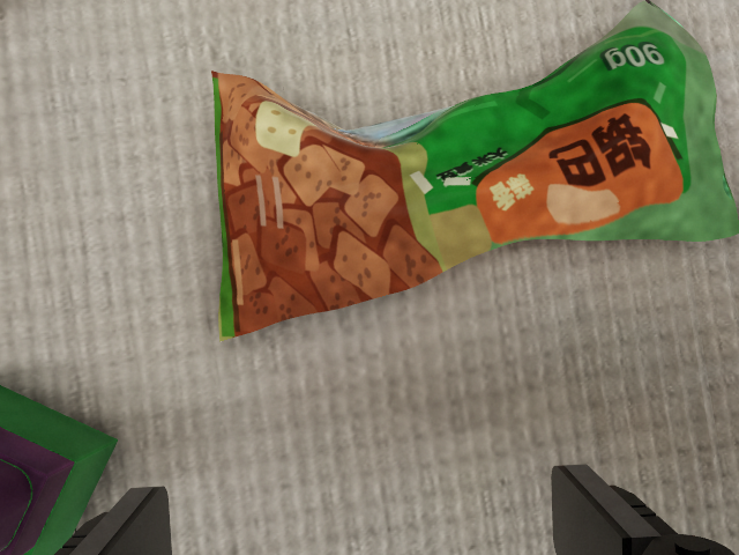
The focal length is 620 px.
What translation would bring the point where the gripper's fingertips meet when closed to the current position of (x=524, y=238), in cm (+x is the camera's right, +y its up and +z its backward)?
(5.6, 6.7, -7.2)

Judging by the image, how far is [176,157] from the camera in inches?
10.14

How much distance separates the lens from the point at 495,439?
25.3 cm

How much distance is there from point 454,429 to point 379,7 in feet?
0.586

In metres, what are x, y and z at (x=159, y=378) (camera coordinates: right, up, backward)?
(-0.085, -0.041, -0.252)

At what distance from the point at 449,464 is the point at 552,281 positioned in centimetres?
8.6

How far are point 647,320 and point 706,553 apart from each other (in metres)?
0.176

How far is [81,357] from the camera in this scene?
0.825 feet

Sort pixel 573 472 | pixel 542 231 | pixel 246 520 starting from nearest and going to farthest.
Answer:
pixel 573 472
pixel 542 231
pixel 246 520

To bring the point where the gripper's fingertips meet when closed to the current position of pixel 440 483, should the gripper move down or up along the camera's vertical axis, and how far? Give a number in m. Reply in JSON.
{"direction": "down", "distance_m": 0.030}

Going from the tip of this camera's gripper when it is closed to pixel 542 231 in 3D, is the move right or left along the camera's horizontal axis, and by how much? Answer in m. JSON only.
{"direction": "right", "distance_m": 0.062}

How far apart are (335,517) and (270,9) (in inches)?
8.32

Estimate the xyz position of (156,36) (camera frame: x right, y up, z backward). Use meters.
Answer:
(-0.089, 0.101, -0.261)

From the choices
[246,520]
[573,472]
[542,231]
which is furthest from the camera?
[246,520]

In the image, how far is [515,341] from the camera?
255mm

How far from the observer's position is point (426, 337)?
256mm

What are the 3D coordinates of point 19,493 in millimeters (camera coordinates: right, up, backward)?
(-105, -64, -186)

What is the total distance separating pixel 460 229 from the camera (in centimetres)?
21.5

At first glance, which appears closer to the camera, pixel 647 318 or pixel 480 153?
pixel 480 153

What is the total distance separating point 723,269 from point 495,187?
117 mm

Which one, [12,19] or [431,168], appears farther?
[12,19]

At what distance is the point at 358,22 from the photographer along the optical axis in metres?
0.262

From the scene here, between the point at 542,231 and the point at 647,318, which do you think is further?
the point at 647,318

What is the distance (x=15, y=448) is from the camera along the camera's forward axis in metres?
0.202

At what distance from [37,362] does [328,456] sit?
12.4 cm

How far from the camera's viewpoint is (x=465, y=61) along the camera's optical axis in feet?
0.860

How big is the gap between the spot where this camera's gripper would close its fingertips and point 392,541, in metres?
0.119
